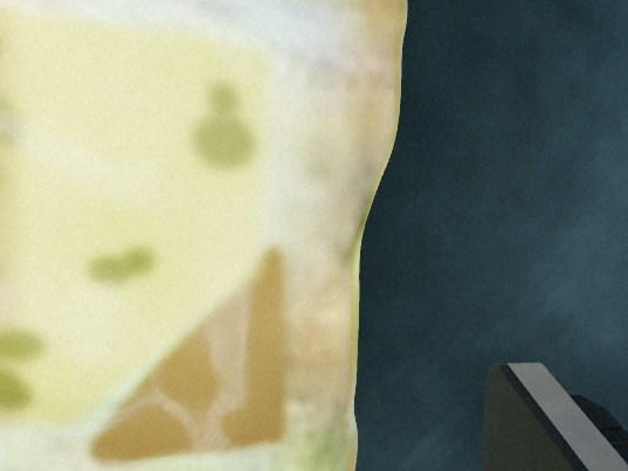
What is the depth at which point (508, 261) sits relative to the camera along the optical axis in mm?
176

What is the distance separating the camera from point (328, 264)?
0.118m

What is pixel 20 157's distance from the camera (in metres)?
0.110

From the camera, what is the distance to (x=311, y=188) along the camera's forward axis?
0.115m

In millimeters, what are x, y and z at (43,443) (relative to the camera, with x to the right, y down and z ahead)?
(-33, 26, 120)

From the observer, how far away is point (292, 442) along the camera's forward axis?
12.2 cm

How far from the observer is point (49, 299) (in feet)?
0.379

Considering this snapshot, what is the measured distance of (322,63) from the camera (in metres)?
0.111

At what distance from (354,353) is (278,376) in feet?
0.035

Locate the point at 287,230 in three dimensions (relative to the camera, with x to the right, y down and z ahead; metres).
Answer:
(-0.003, -0.001, 0.116)

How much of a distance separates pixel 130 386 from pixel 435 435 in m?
0.081

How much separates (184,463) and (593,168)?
91 millimetres

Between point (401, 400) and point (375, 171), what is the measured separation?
7.5cm

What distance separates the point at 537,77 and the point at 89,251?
8.7 cm

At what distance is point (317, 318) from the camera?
120mm

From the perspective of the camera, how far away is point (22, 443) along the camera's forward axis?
0.120 meters

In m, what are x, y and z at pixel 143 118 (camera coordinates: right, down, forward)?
(-0.019, -0.013, 0.111)

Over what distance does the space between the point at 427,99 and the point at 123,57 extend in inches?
2.72
